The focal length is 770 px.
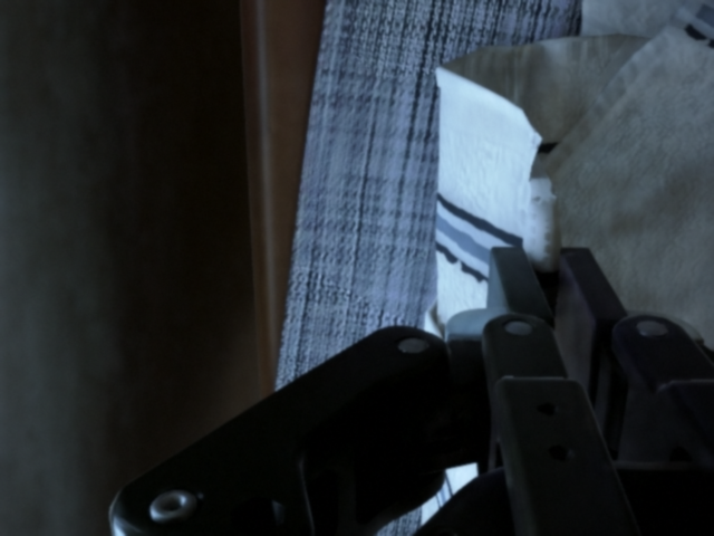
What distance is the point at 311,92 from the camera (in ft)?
0.865

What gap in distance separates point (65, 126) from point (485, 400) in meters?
0.238

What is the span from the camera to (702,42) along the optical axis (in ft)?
0.809

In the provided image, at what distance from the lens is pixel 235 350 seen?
2.214ft

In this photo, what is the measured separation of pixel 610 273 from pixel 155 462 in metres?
0.284

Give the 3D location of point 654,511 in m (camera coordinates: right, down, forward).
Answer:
(0.034, 0.028, 0.089)

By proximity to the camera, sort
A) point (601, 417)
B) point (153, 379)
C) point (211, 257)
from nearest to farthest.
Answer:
point (601, 417) → point (153, 379) → point (211, 257)

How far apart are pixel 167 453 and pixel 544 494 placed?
1.352ft

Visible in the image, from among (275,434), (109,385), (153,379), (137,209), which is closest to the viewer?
(275,434)

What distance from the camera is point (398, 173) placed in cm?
26.9

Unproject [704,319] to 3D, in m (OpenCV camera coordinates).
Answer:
(0.125, 0.019, 0.277)

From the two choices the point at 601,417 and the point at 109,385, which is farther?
the point at 109,385

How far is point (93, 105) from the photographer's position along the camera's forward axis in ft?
1.084

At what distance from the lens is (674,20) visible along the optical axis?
245mm

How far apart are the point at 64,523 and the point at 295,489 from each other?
258 mm

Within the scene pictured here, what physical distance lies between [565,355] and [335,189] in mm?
134

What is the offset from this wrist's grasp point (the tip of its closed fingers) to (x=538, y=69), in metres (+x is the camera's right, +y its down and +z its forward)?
(0.020, -0.069, 0.081)

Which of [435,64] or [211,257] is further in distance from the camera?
[211,257]

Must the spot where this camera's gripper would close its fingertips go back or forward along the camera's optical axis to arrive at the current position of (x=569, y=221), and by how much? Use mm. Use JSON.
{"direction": "forward", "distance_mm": 96}

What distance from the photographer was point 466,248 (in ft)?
0.670

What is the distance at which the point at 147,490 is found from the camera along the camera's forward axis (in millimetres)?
89

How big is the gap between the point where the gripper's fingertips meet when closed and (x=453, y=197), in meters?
0.047

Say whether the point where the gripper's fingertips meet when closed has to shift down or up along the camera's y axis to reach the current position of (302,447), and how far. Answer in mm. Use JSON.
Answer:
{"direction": "down", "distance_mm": 18}

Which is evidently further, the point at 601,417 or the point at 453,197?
the point at 453,197

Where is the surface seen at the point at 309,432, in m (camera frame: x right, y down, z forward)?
(-0.006, 0.021, 0.100)

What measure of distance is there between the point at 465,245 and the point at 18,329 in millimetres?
161

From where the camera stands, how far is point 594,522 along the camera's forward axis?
0.078m
